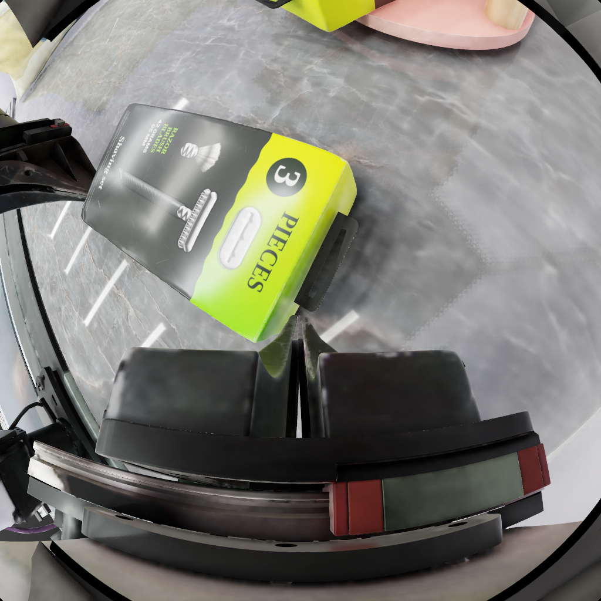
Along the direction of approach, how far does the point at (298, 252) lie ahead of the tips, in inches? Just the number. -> 0.5
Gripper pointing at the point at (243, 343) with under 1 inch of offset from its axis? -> No.
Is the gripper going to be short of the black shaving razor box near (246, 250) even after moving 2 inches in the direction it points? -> No.
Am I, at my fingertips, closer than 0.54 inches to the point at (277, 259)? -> No.
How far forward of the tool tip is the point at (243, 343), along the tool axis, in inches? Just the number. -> 0.6
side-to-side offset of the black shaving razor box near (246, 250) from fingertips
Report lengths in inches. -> 1.0 to the left
